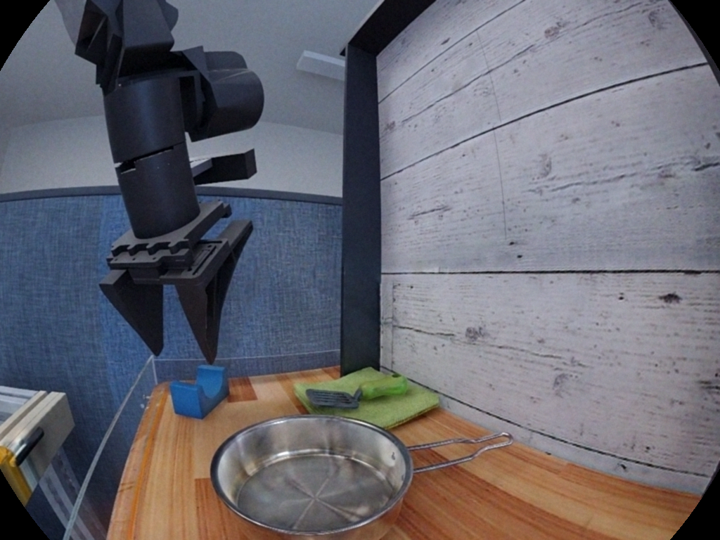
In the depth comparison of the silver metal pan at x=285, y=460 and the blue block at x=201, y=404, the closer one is the silver metal pan.
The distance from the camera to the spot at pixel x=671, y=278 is 0.078 m.
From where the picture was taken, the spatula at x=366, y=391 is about 0.227 m away.
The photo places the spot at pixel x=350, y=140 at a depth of 0.291 m.
